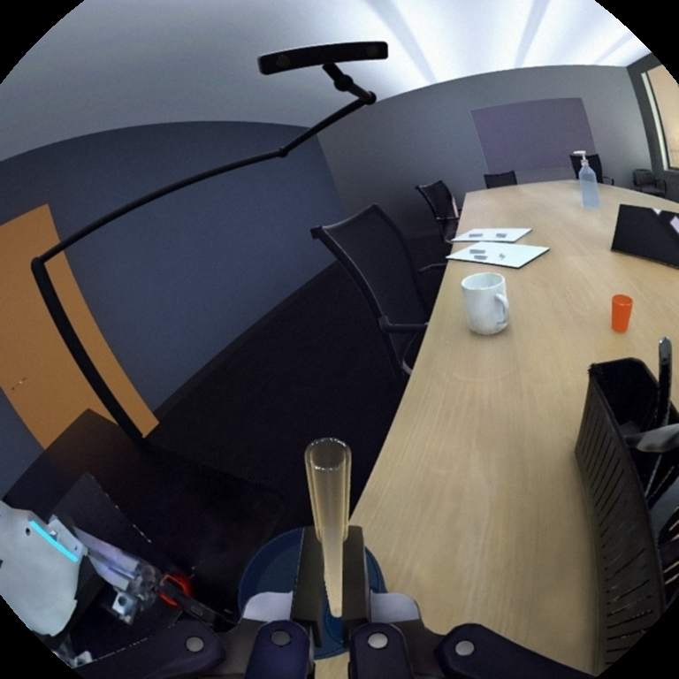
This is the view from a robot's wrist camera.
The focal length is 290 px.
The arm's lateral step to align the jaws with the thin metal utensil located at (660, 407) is 20.2 centimetres right.
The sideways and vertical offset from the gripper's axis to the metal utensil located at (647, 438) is 16.9 centimetres right and 1.6 centimetres up.
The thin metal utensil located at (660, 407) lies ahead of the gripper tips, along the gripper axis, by 1.9 centimetres.
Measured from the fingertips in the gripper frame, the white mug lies 23.7 centimetres right, 8.9 centimetres up and 36.6 centimetres forward.
